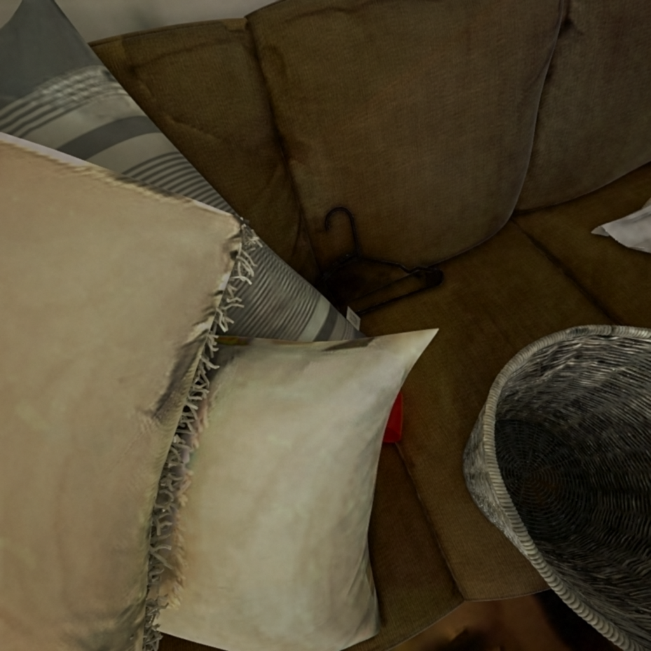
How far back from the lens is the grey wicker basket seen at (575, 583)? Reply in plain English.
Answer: Looks like 29.9 cm.
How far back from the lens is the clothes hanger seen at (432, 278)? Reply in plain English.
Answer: Looks like 65.7 cm.
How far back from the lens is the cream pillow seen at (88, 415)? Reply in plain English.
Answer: Looks like 19.1 cm.
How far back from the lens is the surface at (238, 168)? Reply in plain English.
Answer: Looks like 46.4 cm.
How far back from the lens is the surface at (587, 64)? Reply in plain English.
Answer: Looks like 54.3 cm.
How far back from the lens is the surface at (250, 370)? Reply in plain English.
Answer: Looks like 30.2 cm.
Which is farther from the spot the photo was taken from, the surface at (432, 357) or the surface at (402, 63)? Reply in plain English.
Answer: The surface at (432, 357) is deeper.
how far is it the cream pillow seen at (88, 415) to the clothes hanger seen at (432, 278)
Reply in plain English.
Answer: About 63.5 cm.
